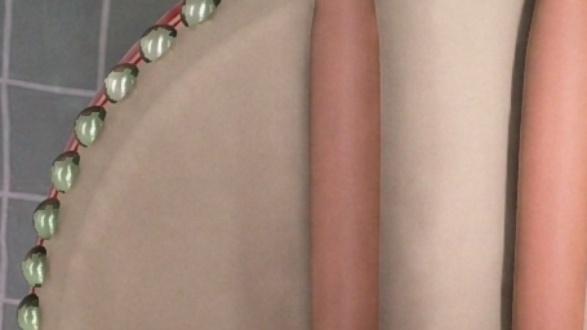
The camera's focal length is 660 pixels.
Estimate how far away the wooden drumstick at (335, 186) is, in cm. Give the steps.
Actual span ≈ 1.5 cm
Endpoints: (309, 186), (380, 186)
Span in pixels = 380 - 309 = 71 px
Depth = focal length · actual span / span in pixels = 660 · 1.5 / 71 = 13.9 cm
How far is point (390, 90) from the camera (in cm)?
14.3
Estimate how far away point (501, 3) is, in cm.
14.0
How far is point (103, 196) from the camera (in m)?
0.147
